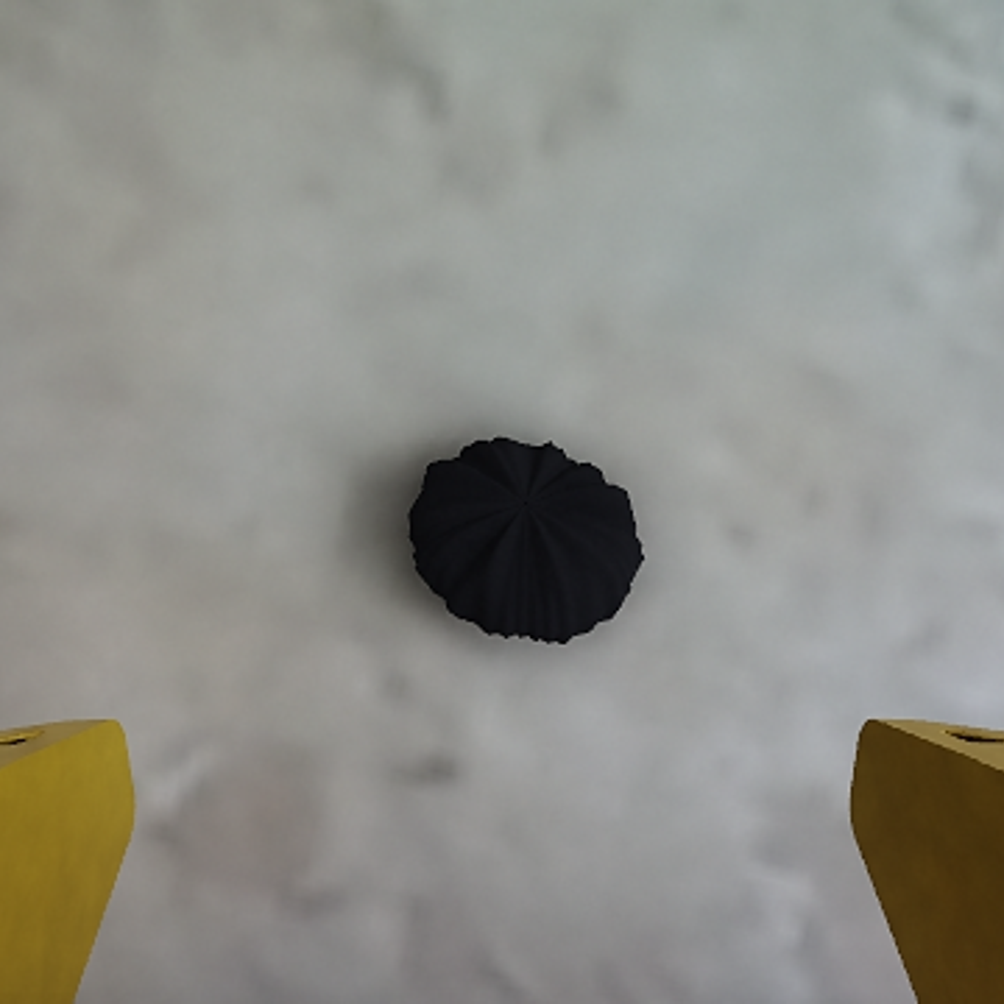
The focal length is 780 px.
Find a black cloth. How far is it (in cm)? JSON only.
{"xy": [508, 520], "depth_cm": 18.9}
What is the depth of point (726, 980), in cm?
20.5
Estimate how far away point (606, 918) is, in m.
0.206
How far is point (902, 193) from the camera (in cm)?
21.0
